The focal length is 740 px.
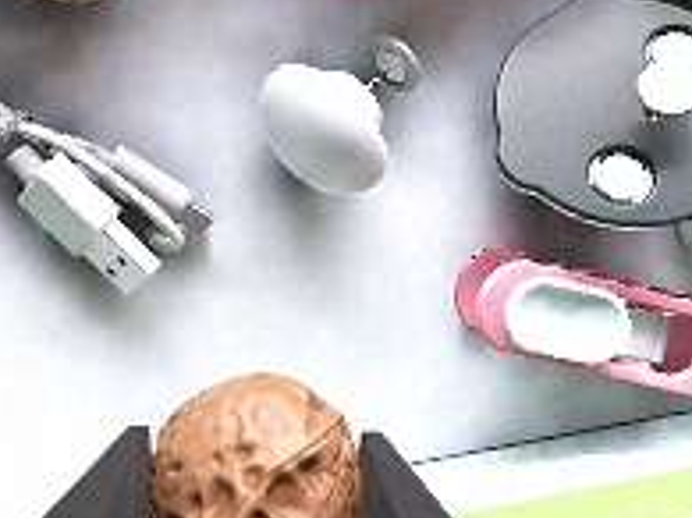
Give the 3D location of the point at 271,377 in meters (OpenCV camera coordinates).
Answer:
(-0.012, 0.016, 0.106)

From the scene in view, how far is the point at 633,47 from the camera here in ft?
0.466

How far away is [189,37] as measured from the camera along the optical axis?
13.6cm

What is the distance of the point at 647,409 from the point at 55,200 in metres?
0.132

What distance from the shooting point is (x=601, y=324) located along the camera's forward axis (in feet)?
0.474

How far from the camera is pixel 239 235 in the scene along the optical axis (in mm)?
145

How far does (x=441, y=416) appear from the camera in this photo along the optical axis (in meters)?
0.162

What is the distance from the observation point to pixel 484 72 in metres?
0.150

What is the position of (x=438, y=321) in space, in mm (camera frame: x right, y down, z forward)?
(17, 12, 158)

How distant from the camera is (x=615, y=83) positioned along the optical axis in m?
0.140

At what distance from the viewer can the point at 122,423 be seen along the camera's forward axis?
14.7 cm
